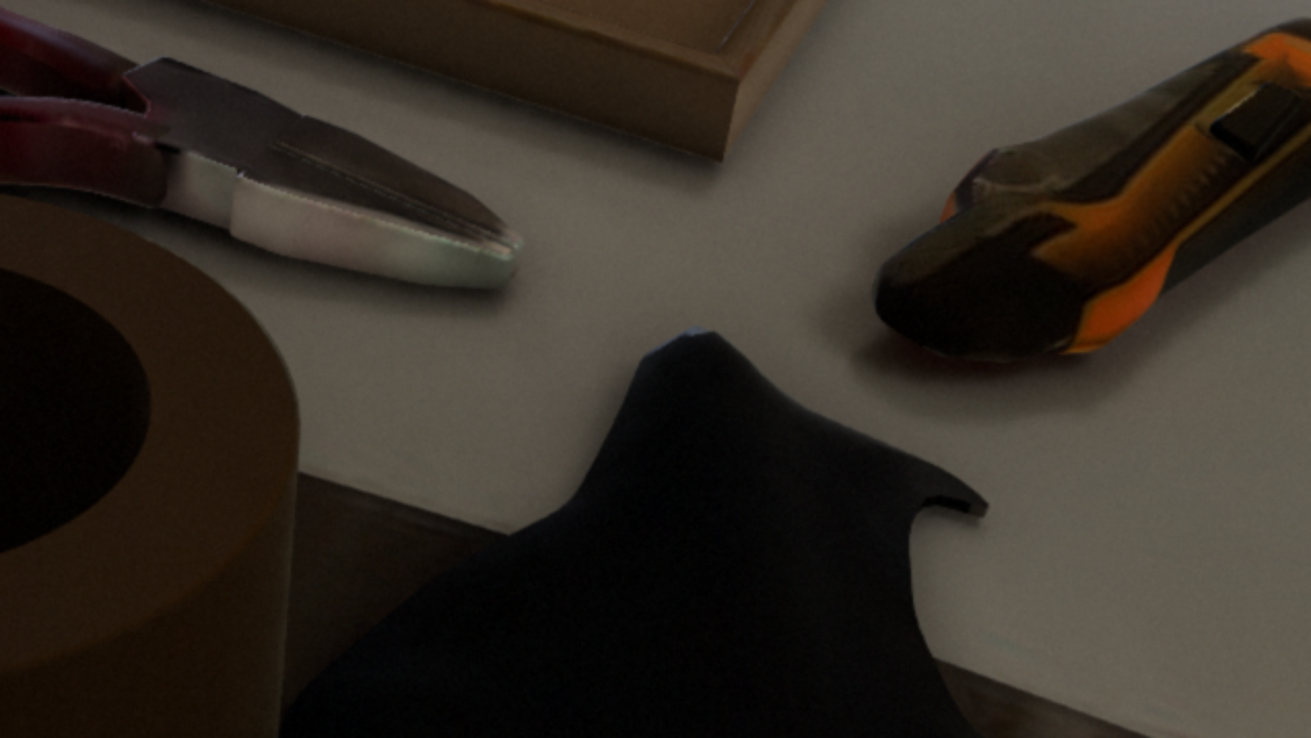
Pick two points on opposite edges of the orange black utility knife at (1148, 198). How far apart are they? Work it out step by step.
Actual span ≈ 3.4 cm
Endpoints: (1092, 115), (1197, 271)
Span in the image = sqrt((1197 - 1092)^2 + (271 - 115)^2) = 188 px
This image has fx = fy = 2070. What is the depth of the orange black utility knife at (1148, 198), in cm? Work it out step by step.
Distance from the camera = focal length * actual span / span in the image = 2070 * 3.4 / 188 = 37.4 cm
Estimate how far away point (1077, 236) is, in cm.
33.6
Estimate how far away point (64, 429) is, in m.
0.244
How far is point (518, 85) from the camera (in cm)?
37.8
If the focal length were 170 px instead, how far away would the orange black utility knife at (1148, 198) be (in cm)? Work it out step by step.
Distance from the camera = focal length * actual span / span in the image = 170 * 3.4 / 188 = 3.1 cm
